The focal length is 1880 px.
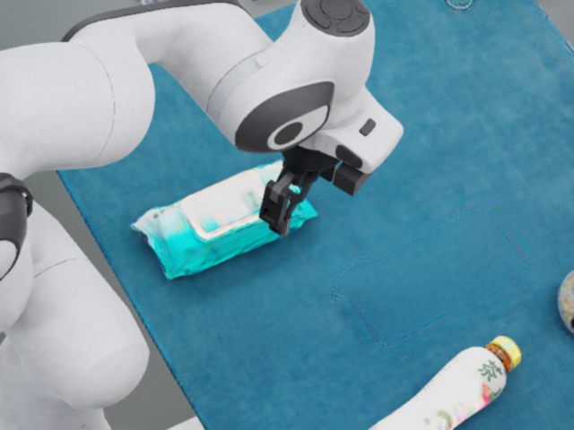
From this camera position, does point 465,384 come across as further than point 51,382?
Yes

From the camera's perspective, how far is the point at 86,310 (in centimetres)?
180.1

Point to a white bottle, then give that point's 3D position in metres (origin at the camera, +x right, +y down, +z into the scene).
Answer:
[427,408], at (0.160, 0.221, 2.147)

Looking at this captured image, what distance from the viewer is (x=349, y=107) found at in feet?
6.17

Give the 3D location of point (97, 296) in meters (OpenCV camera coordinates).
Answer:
(-0.183, 0.079, 1.816)

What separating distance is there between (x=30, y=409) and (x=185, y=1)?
460 mm

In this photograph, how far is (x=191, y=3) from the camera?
1.82 m

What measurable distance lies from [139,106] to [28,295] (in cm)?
23.4

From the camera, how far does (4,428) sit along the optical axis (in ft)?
6.63

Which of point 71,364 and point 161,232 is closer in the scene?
point 71,364

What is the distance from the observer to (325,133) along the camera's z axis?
6.202 feet

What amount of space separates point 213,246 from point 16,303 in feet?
1.88

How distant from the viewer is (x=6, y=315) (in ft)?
5.64

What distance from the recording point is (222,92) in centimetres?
179.4

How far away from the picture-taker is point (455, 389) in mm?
2163

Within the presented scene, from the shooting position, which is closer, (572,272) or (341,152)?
(341,152)

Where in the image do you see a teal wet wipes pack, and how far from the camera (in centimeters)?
(196, 244), 226.7 centimeters

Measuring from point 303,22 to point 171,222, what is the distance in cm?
55.5

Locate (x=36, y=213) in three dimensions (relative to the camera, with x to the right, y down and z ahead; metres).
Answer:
(-0.248, -0.001, 1.862)
